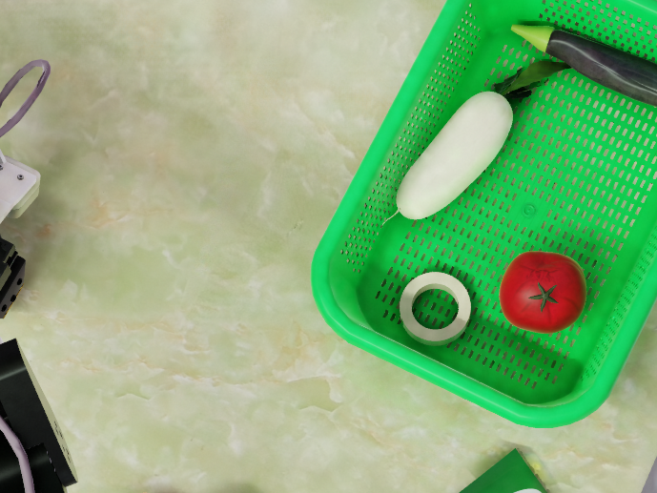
### does the beige tape roll @ (x=455, y=333) exceed 4 m in distance from the camera
A. Yes
B. No
B. No

### Check: the white long vegetable @ (x=433, y=180) nearer than 0.86 m to camera?
A. No
B. Yes
A. No

### From where this photo was taken, how far away is the dark long vegetable @ (x=611, y=67)?
A. 4.24 m
B. 2.15 m
B. 2.15 m

### Tell me if the red round fruit @ (x=560, y=284) is nearer to the camera than 4 m.
A. Yes
B. No
A. Yes

### Estimate the true distance between the white long vegetable @ (x=433, y=180) and the beige tape roll @ (x=455, y=333).
A. 0.29 m
B. 0.13 m
C. 0.06 m
B. 0.13 m

